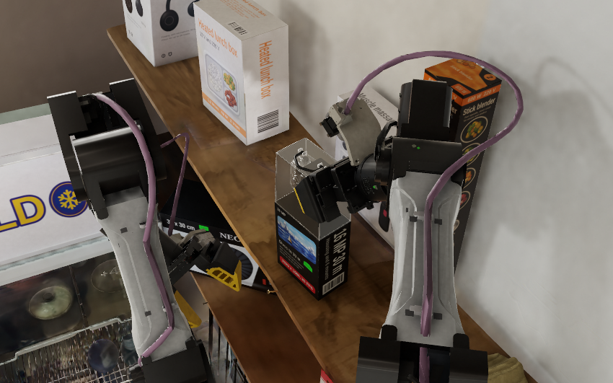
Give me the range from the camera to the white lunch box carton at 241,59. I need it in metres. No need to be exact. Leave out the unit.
1.1
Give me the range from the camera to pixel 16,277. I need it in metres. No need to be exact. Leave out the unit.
1.3
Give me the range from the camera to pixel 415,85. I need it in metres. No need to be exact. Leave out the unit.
0.7
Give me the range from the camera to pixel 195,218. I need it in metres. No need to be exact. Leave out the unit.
1.4
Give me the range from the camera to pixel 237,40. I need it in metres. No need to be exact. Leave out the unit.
1.1
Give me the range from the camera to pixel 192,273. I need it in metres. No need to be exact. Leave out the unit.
1.5
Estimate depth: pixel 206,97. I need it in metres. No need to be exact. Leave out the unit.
1.3
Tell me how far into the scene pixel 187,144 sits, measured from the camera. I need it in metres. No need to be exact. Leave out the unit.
1.0
